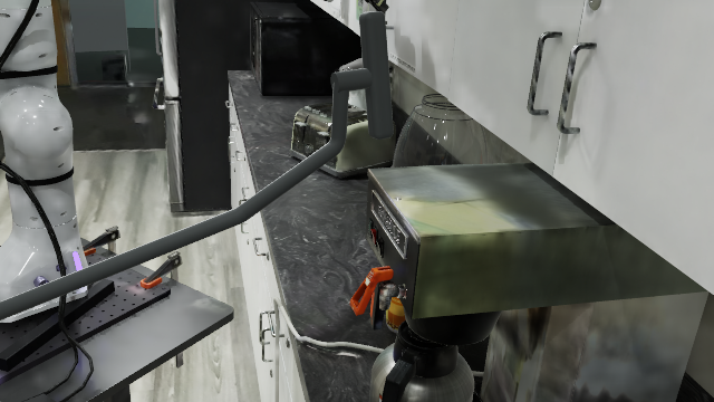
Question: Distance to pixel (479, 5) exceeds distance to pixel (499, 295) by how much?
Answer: around 11.2 in

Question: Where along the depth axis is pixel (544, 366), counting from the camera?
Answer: around 35.0 in

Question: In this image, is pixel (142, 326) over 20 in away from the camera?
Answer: yes

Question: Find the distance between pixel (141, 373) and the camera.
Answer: around 44.9 in

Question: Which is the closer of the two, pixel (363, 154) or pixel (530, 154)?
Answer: pixel (530, 154)

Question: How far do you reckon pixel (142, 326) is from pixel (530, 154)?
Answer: around 31.1 in

